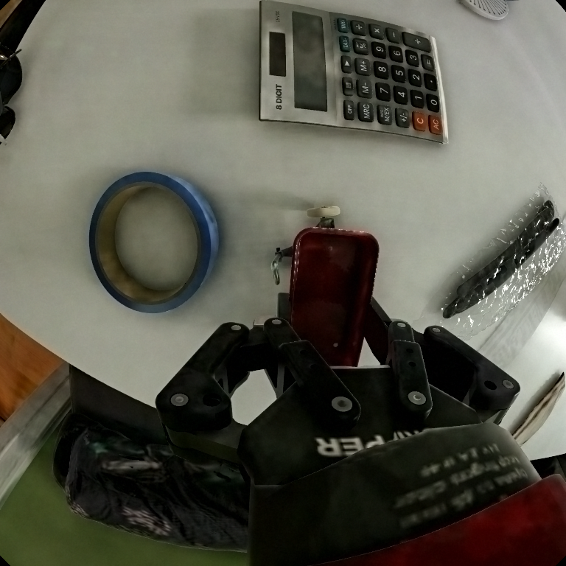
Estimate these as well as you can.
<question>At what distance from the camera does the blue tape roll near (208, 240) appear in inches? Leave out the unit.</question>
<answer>6.3</answer>
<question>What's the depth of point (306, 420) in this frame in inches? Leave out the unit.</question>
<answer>2.8</answer>
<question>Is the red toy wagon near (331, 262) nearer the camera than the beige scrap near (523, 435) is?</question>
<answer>Yes.</answer>
